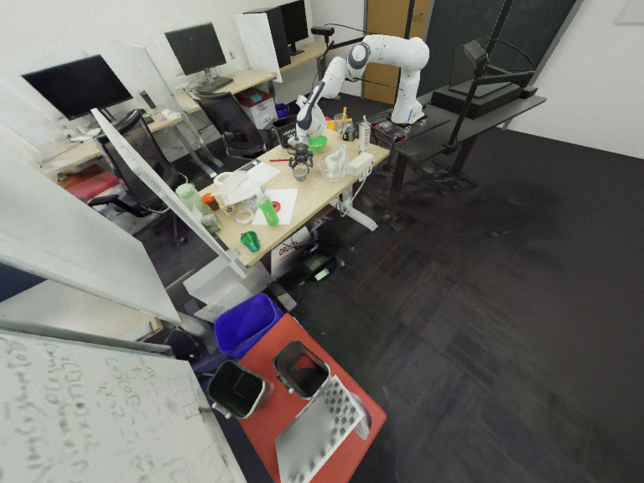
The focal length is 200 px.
**Say the depth of the black bin at (251, 389).**
About 795 mm

**Say the depth of the white power box at (353, 170).**
About 1191 mm

**Say the depth of point (232, 386).**
About 799 mm

**Say the depth of point (368, 142).**
About 1237 mm

**Say the depth of the green bottle at (273, 220).**
About 1020 mm

**Say the depth of point (358, 69).**
About 1064 mm

**Please tell me the depth of point (287, 223) as seen from the camera.**
About 1054 mm

**What depth does the camera see point (297, 131) at?**
About 1221 mm

